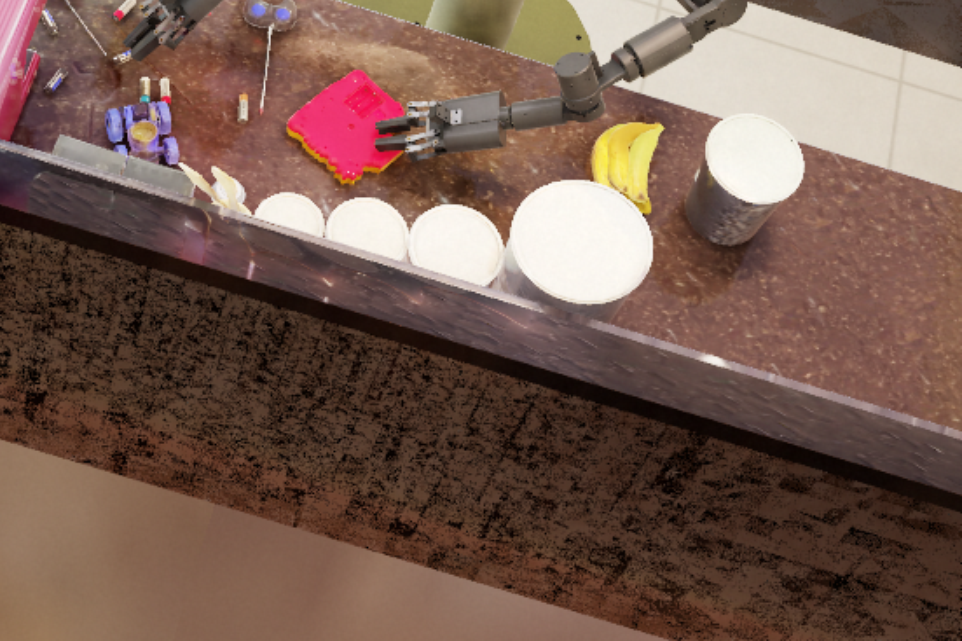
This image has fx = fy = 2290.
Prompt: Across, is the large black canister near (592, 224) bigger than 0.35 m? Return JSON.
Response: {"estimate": false}

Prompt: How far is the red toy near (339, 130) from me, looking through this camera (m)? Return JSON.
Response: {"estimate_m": 3.75}

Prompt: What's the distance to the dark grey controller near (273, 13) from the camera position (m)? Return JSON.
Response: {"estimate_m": 3.86}

